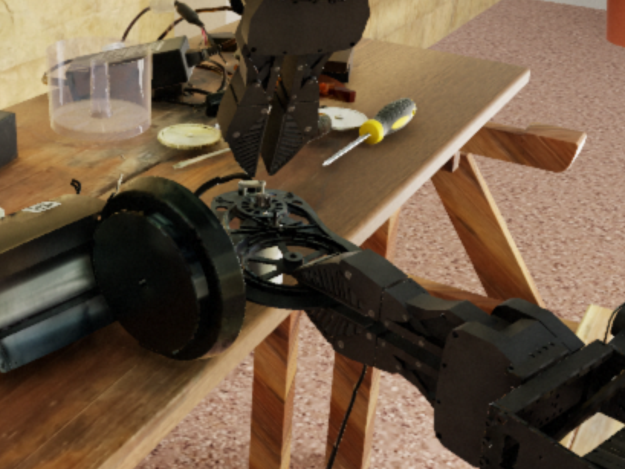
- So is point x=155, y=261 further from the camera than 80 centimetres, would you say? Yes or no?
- No.
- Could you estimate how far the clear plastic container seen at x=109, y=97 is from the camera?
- 98.3 centimetres.
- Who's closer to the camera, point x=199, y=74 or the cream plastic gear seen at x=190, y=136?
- The cream plastic gear seen at x=190, y=136.
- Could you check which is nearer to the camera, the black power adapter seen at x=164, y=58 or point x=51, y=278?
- Point x=51, y=278.
